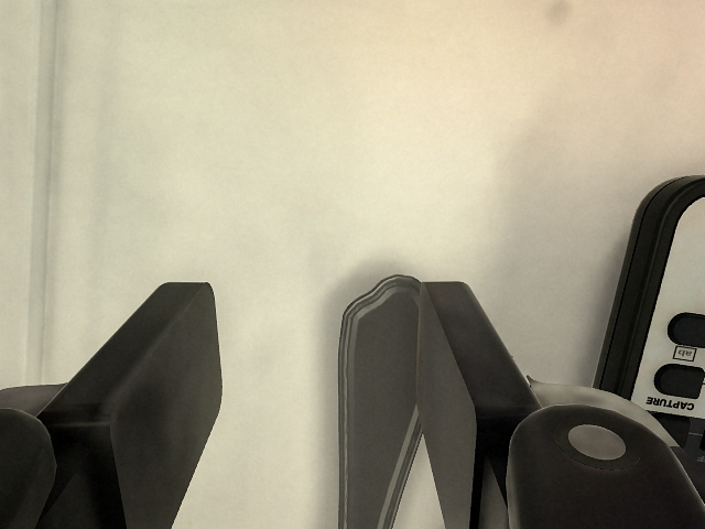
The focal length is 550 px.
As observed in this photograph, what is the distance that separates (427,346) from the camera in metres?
0.08

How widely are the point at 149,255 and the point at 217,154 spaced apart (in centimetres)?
2.5

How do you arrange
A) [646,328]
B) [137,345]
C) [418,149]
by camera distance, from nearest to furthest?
1. [137,345]
2. [646,328]
3. [418,149]

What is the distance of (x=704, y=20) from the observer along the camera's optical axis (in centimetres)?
10.5

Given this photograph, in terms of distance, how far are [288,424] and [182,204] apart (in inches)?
2.06

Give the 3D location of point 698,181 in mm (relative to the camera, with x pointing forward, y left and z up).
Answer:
(85, -54, 13)

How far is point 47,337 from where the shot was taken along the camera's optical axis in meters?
0.12

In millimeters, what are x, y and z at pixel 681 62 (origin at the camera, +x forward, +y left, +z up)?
(106, -63, 39)

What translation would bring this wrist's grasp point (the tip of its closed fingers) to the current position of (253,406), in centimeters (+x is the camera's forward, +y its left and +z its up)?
(3.2, 1.6, -2.0)

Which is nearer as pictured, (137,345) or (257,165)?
(137,345)

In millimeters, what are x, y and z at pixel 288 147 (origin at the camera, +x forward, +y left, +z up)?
(110, 13, 23)

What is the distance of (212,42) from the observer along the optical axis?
0.11 m

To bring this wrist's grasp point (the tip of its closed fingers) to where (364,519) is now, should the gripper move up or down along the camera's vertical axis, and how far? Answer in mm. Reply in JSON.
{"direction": "down", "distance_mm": 43}

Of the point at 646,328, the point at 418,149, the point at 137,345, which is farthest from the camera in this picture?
the point at 418,149

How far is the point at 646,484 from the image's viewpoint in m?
0.04

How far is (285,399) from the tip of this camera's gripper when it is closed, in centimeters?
3.8

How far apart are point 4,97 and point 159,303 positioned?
0.06 metres

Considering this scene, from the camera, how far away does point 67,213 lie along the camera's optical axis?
113 mm

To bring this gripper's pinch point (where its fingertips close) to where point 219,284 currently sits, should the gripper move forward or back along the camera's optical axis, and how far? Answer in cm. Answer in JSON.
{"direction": "forward", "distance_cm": 2.8}

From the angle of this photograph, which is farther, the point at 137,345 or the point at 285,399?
the point at 285,399

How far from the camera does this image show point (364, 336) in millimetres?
110

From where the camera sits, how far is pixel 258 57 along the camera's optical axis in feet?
0.35

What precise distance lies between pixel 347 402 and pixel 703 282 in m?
0.07

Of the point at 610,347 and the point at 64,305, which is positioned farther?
the point at 64,305

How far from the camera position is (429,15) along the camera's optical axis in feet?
0.34

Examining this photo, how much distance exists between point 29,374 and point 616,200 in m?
0.13

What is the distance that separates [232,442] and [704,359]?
0.305 ft
